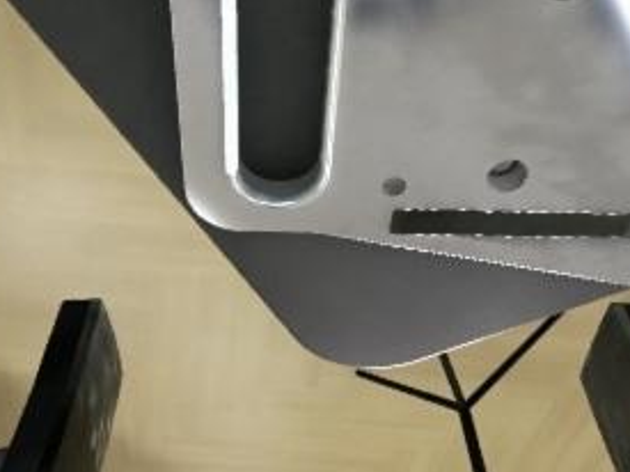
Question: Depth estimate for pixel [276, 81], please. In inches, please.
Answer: 8.4 inches, roughly.

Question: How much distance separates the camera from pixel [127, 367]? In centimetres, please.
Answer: Estimated at 150.4 centimetres.

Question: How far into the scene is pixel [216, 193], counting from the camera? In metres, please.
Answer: Roughly 0.220 metres.

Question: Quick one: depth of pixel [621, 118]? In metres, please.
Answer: It's 0.207 metres away.

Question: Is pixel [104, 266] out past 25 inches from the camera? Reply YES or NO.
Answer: YES

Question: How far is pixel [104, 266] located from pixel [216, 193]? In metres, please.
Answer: I get 1.137 metres.

